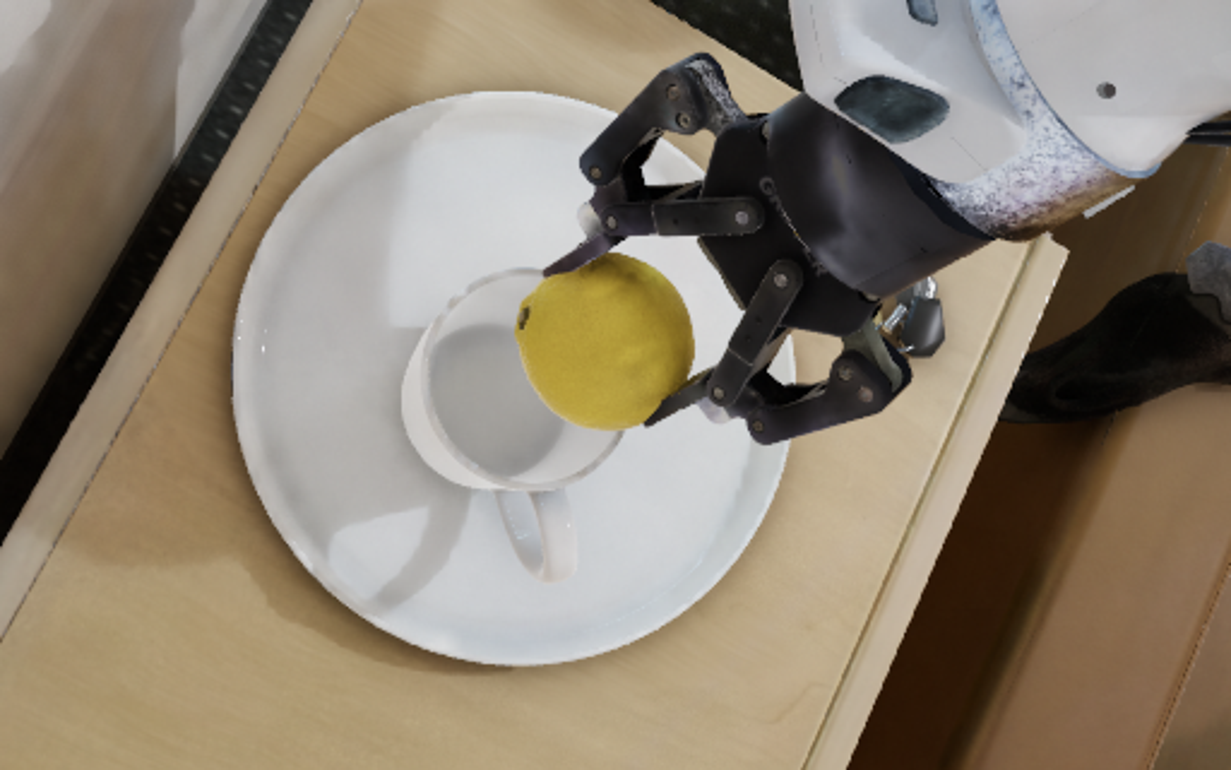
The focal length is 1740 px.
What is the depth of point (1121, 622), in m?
0.94
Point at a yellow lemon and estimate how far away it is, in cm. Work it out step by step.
Position in the image: (631, 362)
Edge pixels: (529, 378), (687, 311)
Span in the image = sqrt((687 - 529)^2 + (378 - 311)^2) = 172 px
Real span: about 6.5 cm
Distance = focal length * real span / span in the image = 1740 * 6.5 / 172 = 65.8 cm
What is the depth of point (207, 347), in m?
0.79
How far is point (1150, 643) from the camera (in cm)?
94.1
